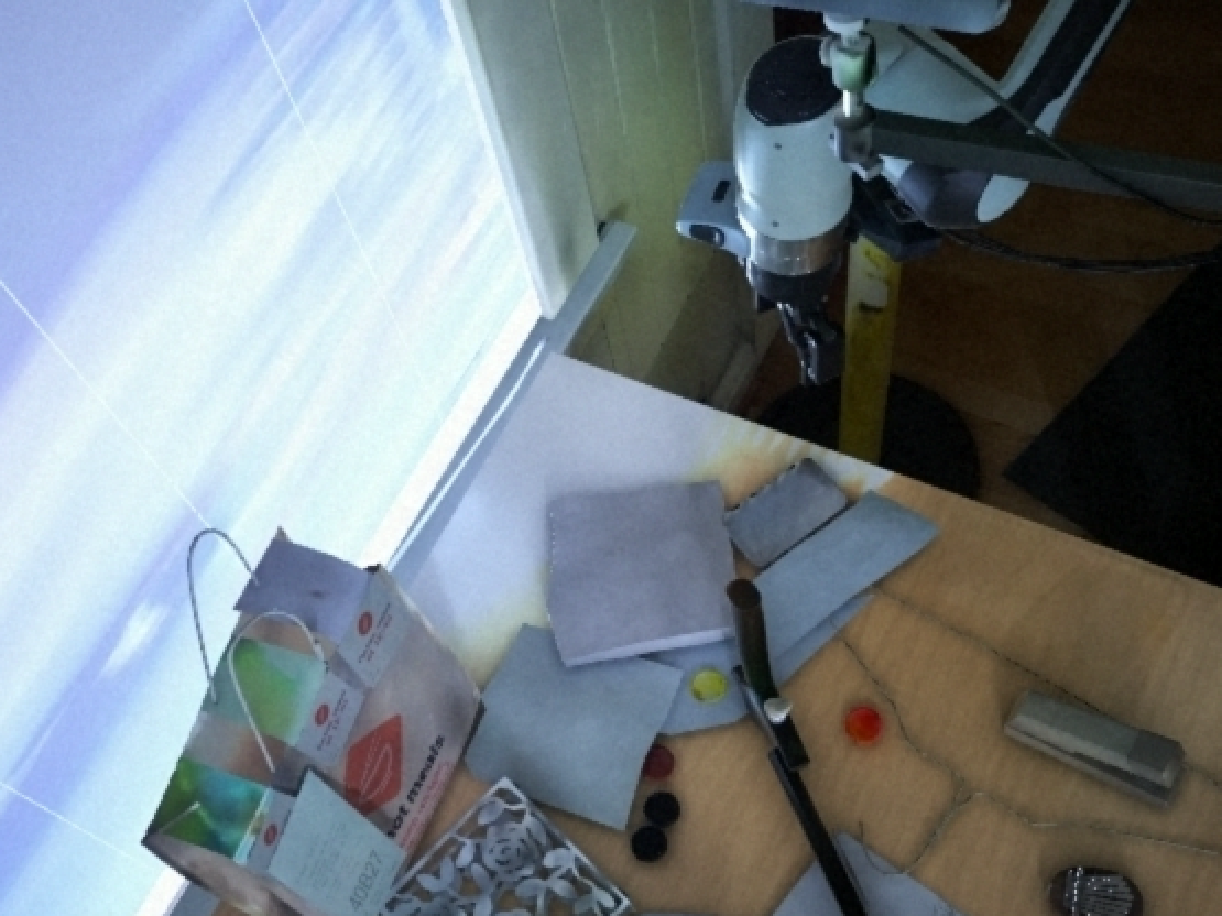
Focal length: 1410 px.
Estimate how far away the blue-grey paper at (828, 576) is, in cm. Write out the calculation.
Real size ≈ 8.0 cm
Edge pixels: (799, 546), (859, 609)
Size in pixels = √((859 − 799)² + (609 − 546)²) = 87 px
Distance from the camera = focal length × real size / size in pixels = 1410 × 8.0 / 87 = 129.7 cm
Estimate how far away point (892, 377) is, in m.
2.195
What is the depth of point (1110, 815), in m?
1.150
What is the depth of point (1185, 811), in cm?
114.0
